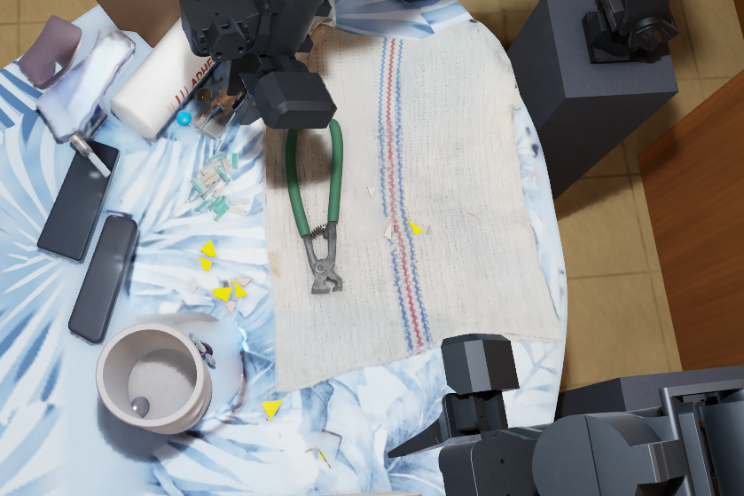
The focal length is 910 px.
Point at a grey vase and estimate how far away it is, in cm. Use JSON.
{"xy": [168, 373], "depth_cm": 91.0}
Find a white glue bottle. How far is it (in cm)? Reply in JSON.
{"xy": [157, 87], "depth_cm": 95.2}
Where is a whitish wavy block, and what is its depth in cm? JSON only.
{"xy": [100, 71], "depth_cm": 97.1}
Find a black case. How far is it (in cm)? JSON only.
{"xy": [116, 245], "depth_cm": 93.7}
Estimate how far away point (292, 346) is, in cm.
93.9
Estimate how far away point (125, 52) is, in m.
0.990
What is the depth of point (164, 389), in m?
0.905
